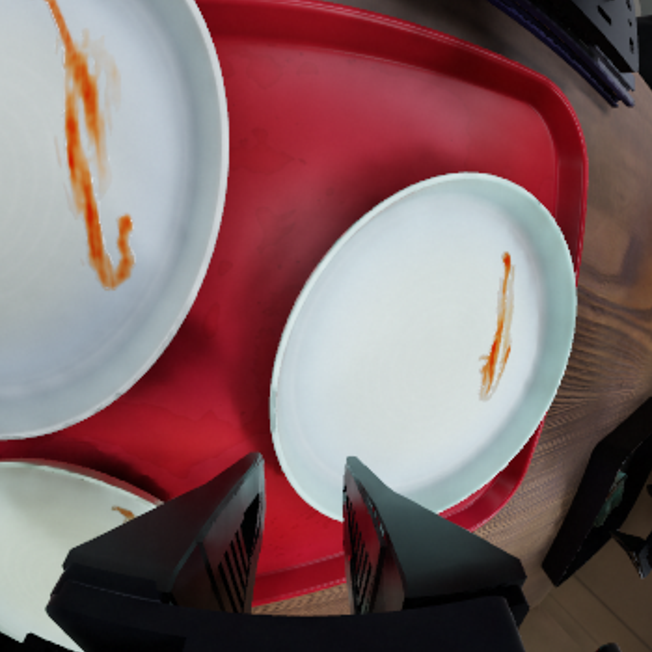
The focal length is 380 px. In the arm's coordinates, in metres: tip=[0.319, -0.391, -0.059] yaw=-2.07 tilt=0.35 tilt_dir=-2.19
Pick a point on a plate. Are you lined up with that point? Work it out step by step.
Plate: at (423, 285)
Where the gripper would land: (279, 421)
Error right in the picture: about 0.071 m
Error up in the picture: about 0.048 m
Picture right, in the arm's axes = (cos(yaw), sin(yaw)) = (cos(-2.07), sin(-2.07)) = (-0.479, -0.878)
Picture up, in the arm's axes = (-sin(yaw), cos(yaw)) = (0.878, -0.479)
Move = error right * picture right + error up * picture up = 0.071 * (-0.479, -0.878) + 0.048 * (0.878, -0.479) = (0.008, -0.085) m
New position = tip + move = (0.319, -0.391) + (0.008, -0.085) = (0.327, -0.476) m
Length of the move = sqrt(0.008^2 + (-0.085)^2) = 0.085 m
Lined up (within 0.02 m)? 0.085 >= 0.02, so no
